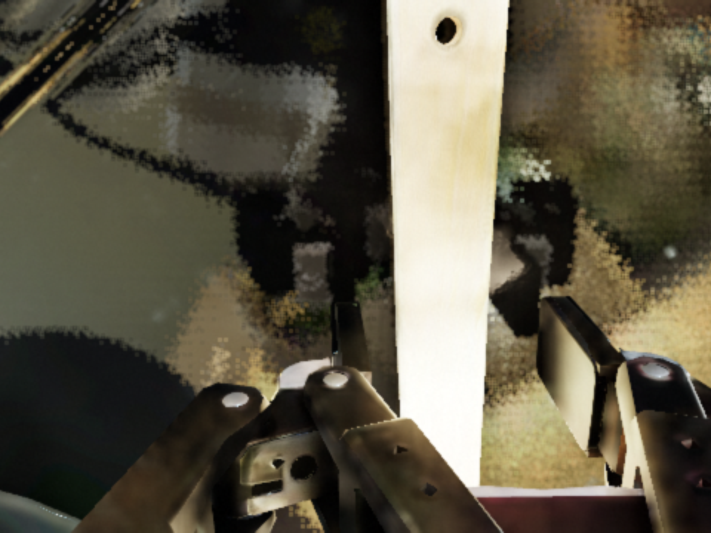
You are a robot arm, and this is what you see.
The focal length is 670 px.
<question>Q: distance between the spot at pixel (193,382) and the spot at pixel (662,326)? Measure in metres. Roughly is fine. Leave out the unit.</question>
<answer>0.13</answer>
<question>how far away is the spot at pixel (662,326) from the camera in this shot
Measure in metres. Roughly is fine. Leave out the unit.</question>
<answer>0.18</answer>
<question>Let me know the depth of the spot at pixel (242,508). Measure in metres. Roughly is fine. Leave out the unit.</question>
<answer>0.12</answer>
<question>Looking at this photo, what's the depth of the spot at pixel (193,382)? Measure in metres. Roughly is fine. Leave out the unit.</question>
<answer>0.18</answer>
